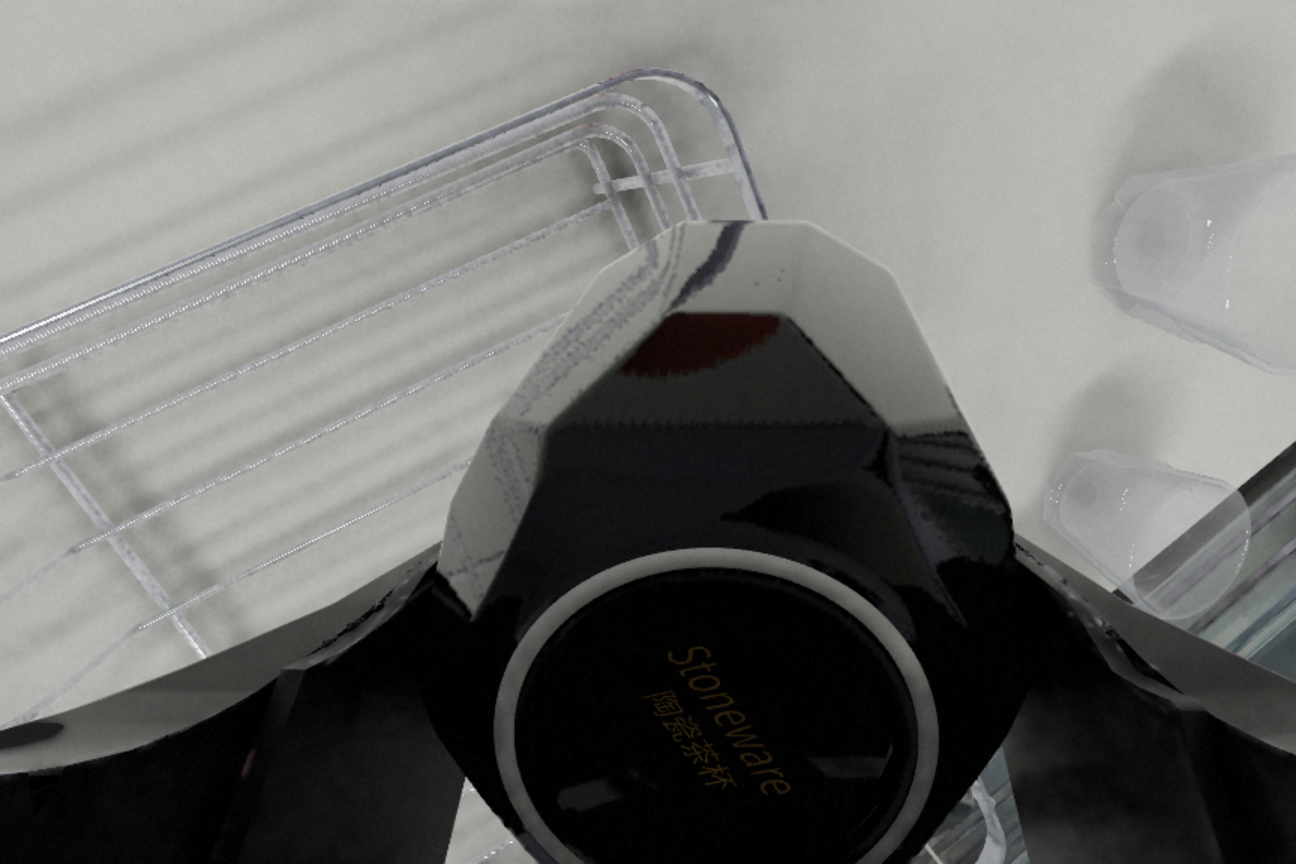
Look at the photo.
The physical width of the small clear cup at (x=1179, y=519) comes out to 2.3 inches.
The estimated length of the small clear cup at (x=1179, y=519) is 3.4 inches.
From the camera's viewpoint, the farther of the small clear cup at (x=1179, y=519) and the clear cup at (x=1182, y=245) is the small clear cup.
